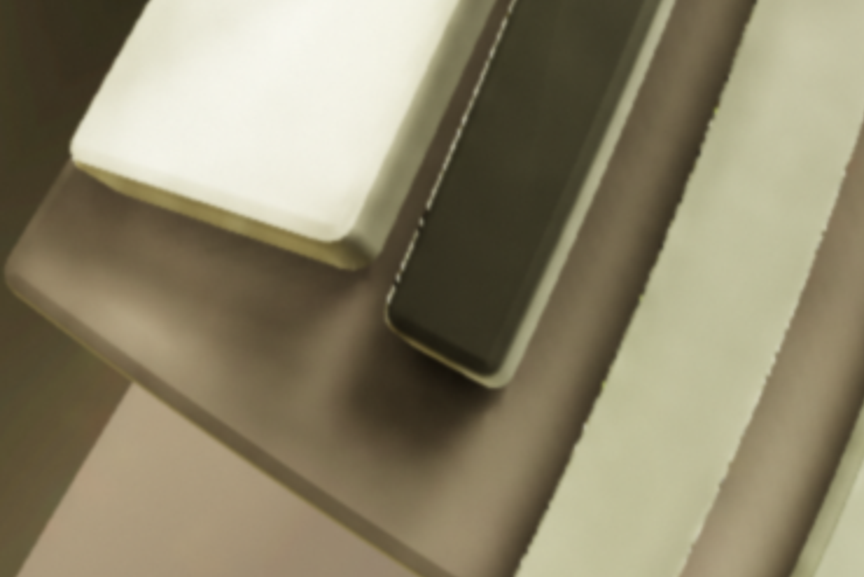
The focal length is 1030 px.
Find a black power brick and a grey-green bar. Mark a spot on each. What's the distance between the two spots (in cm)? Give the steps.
Black power brick: at (510, 227), depth ≈ 19.2 cm
Grey-green bar: at (811, 52), depth ≈ 18.8 cm
Gap in the image plane ≈ 7.0 cm
Depth gap = 19.2 - 18.8 = 0.4 cm
Total distance = √(gap in the image plane² + depth gap²) = √(7.0² + 0.4²) = 7.0 cm
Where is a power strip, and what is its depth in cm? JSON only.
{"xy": [276, 101], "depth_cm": 20.7}
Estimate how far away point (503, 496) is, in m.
0.20
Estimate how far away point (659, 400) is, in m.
0.18
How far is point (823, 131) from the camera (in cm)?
18.3
